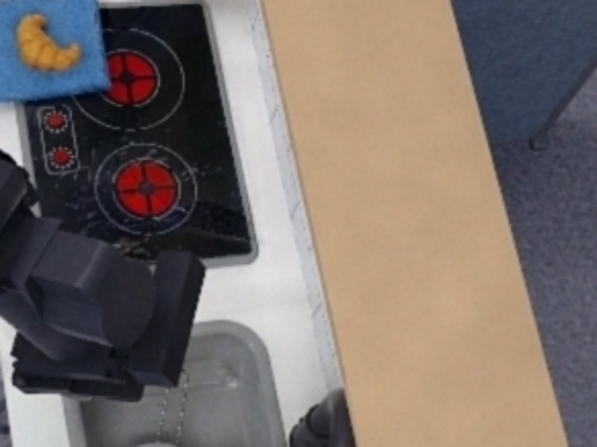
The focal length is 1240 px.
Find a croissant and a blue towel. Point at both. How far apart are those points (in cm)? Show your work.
Croissant: at (56, 56), depth ~ 112.4 cm
Blue towel: at (78, 25), depth ~ 115.1 cm
Difference in the image plane ~ 3.9 cm
Depth difference = 115.1 - 112.4 = 2.7 cm
Straight-line distance = sqrt(difference in the image plane**2 + depth difference**2) = sqrt(3.9**2 + 2.7**2) = 4.7 cm
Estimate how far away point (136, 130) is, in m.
1.146
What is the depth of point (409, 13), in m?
0.730
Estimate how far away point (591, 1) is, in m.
1.617
